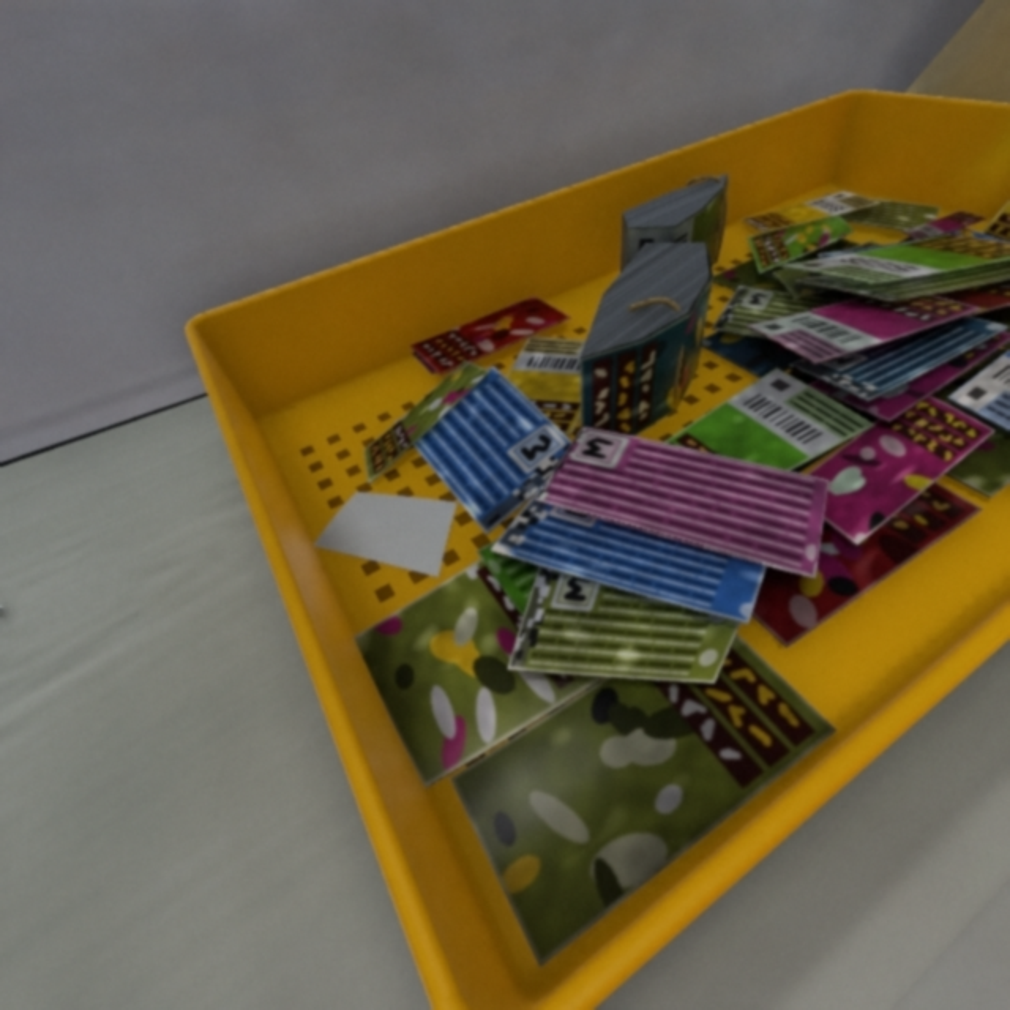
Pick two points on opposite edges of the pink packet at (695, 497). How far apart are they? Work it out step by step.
Actual span ≈ 4.9 cm
Endpoints: (559, 463), (821, 529)
Span in pixels = √((821 - 559)² + (529 - 463)²) = 270 px
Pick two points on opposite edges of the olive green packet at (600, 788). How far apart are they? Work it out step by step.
Actual span ≈ 5.0 cm
Endpoints: (495, 872), (763, 659)
Span in pixels = √((763 - 495)² + (872 - 659)²) = 342 px
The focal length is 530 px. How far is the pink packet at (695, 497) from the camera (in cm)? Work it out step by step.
Depth = focal length × actual span / span in pixels = 530 × 4.9 / 270 = 9.6 cm
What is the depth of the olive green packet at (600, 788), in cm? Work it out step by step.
Depth = focal length × actual span / span in pixels = 530 × 5.0 / 342 = 7.7 cm
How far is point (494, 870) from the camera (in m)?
0.069
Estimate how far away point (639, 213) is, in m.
0.153
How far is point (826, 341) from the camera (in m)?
0.124
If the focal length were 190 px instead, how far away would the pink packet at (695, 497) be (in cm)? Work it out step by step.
Depth = focal length × actual span / span in pixels = 190 × 4.9 / 270 = 3.4 cm
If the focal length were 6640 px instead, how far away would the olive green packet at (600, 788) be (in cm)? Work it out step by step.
Depth = focal length × actual span / span in pixels = 6640 × 5.0 / 342 = 97.1 cm
